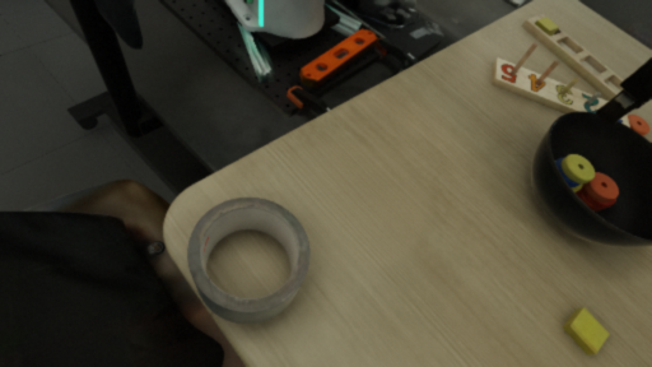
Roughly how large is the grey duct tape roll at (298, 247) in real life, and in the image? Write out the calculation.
Real size: about 10.0 cm
Opposite edges: (248, 197), (248, 323)
Apparent size = 323 - 197 = 126 px
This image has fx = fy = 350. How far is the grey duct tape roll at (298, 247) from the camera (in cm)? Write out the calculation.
Depth = focal length * real size / apparent size = 350 * 10.0 / 126 = 27.8 cm
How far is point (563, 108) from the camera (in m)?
0.52
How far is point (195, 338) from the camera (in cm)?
49.1
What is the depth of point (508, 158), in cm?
45.6
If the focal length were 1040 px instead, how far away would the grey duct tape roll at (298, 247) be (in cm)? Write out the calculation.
Depth = focal length * real size / apparent size = 1040 * 10.0 / 126 = 82.5 cm
